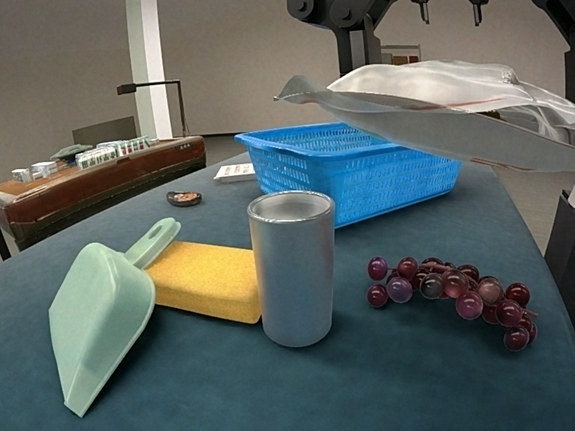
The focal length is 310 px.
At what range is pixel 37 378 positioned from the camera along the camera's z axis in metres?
0.155

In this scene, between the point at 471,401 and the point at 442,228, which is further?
the point at 442,228

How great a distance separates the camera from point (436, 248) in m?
0.315

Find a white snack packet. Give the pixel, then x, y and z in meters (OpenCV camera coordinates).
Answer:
(429, 99), at (0.034, -0.027, 0.064)

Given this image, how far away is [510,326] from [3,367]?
40.4 centimetres

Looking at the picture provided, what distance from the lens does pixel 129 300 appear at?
0.627 ft

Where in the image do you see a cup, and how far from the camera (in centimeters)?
(307, 236), 16.8 centimeters

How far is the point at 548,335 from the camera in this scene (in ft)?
0.559

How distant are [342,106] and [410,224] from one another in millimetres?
343

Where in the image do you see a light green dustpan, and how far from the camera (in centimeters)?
(101, 301), 18.0 centimeters

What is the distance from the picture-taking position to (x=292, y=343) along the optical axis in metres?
0.199

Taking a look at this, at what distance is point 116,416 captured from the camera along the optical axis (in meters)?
0.140

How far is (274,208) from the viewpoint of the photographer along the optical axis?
21.0 cm

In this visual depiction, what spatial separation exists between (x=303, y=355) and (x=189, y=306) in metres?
0.104

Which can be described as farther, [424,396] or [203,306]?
[203,306]

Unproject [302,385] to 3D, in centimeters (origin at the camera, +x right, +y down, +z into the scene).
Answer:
(1.1, 10.6, 17.1)

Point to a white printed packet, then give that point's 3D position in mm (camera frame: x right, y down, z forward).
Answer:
(243,172), at (-90, -88, 617)

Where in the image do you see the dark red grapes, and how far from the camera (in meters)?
(445, 280), 0.190 meters

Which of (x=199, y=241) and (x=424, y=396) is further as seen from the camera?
(x=199, y=241)

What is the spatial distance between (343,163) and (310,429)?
25.4 centimetres

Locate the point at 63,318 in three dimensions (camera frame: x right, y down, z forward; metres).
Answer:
(-0.189, 0.086, 0.198)

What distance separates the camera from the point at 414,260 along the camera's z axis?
0.221 m
